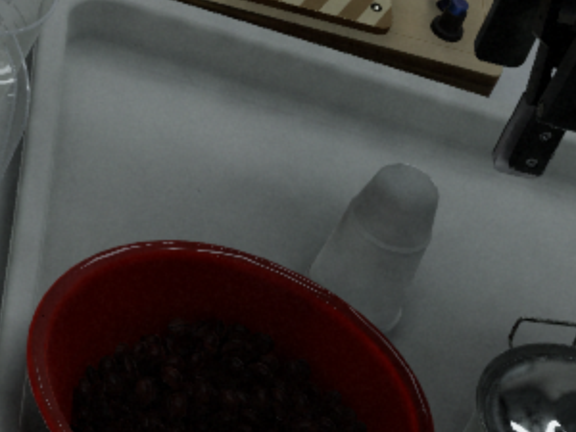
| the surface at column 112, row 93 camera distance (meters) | 1.52 |
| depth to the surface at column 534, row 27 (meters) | 1.34 |
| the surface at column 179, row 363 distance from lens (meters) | 1.37 |
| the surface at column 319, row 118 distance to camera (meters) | 1.56 |
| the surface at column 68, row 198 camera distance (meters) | 1.46 |
